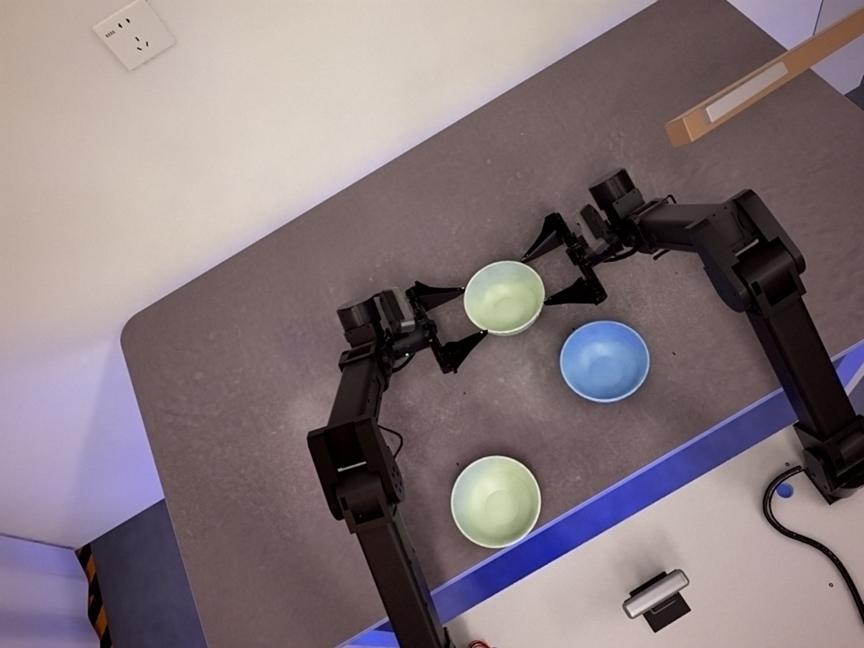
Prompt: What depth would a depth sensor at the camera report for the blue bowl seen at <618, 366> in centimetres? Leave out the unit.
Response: 113.7

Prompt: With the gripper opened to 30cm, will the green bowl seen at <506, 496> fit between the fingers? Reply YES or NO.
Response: YES

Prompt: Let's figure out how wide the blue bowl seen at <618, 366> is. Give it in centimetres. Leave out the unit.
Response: 13.5

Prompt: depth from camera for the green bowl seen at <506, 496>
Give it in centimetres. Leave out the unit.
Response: 109.8

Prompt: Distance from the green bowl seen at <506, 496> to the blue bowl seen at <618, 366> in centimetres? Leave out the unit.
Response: 27.5

